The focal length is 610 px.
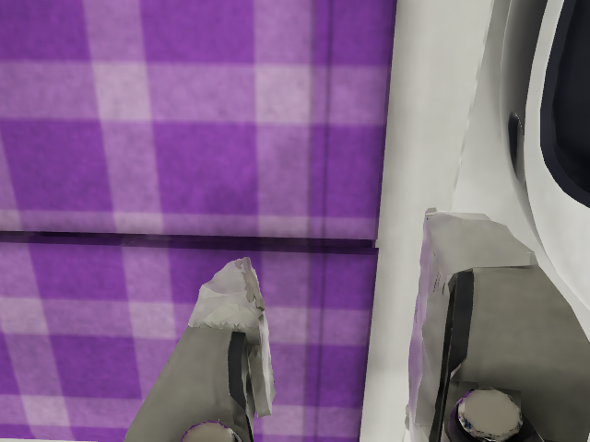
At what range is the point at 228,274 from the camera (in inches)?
4.65

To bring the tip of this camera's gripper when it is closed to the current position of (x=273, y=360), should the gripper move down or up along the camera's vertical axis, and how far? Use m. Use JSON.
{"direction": "down", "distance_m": 0.032}

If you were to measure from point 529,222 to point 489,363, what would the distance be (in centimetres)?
57.8

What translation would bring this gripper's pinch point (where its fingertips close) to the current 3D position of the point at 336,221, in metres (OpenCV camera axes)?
(0.002, -0.011, 0.032)

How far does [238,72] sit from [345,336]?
85 millimetres

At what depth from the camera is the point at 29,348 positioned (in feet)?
0.63

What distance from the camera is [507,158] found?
2.087ft

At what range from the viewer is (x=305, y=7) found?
140 millimetres

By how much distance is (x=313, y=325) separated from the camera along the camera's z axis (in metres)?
0.18

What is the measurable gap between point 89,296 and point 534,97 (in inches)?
17.58

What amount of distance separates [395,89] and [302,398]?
10.2 cm

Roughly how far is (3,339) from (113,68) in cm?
9.7

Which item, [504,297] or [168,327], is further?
[168,327]

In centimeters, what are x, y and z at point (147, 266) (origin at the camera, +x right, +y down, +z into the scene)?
(-4.2, 1.3, 17.5)

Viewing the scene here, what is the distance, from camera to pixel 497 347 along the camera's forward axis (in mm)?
85

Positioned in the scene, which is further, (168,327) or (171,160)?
(168,327)

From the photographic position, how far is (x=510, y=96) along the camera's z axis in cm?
57.5

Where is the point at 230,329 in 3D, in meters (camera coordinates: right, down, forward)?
(-0.011, 0.019, 0.108)

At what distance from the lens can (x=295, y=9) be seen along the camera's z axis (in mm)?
140

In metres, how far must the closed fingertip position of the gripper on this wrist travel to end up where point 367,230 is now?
0.04

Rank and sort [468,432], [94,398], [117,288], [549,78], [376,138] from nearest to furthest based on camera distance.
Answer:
[468,432]
[376,138]
[117,288]
[94,398]
[549,78]

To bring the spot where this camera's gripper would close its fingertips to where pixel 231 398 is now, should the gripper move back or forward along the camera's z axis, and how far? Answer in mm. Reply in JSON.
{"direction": "back", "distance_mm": 36}

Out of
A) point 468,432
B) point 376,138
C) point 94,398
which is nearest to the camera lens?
point 468,432

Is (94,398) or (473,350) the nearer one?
(473,350)

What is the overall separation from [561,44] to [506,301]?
468mm

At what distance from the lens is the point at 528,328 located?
8.4cm

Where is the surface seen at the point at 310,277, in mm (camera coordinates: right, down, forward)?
(4, 16, 174)
